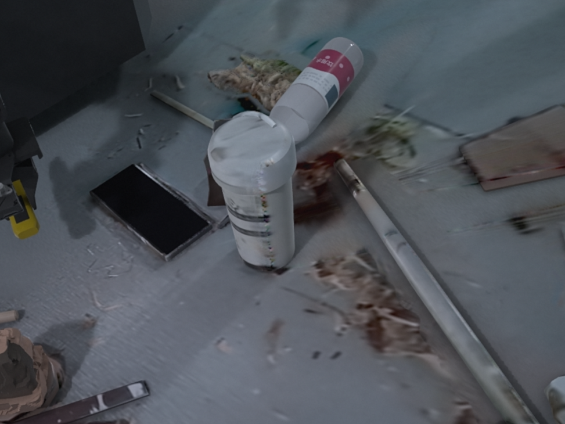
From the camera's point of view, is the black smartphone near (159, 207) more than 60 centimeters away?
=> Yes
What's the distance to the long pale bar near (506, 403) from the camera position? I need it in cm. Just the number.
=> 72.4
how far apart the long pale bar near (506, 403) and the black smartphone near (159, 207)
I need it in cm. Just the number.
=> 48.4
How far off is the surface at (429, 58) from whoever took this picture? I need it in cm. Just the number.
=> 114.0
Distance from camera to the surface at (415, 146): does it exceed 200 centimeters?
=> No
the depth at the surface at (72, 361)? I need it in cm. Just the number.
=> 82.8
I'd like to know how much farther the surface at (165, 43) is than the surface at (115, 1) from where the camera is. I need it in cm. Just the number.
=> 16.8
